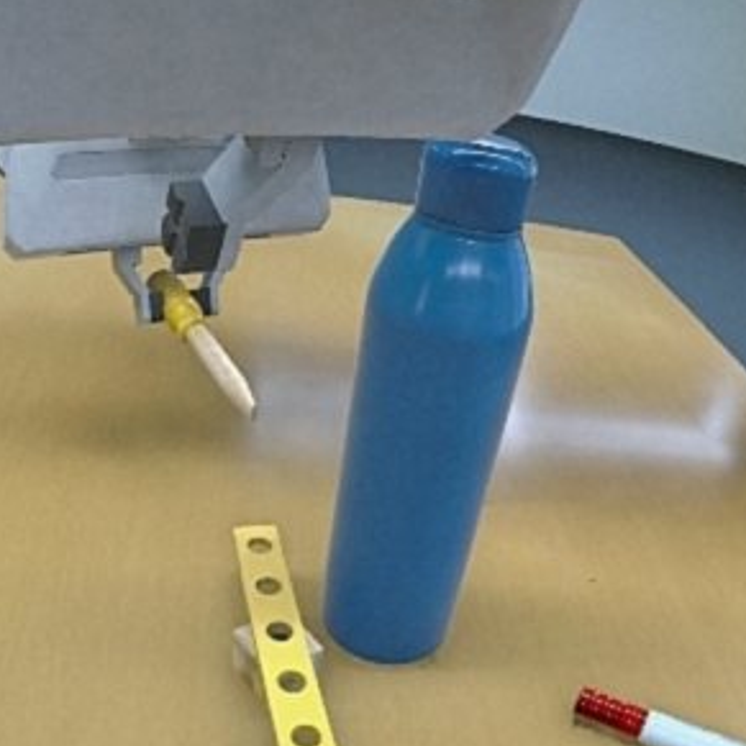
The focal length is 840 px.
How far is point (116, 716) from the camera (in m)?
0.347
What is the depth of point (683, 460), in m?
0.636
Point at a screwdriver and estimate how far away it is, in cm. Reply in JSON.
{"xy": [188, 324], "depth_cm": 44.9}
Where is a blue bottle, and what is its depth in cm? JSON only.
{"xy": [383, 603], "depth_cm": 38.2}
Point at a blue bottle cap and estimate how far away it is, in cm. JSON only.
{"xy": [447, 188], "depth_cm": 29.1}
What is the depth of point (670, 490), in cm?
59.4
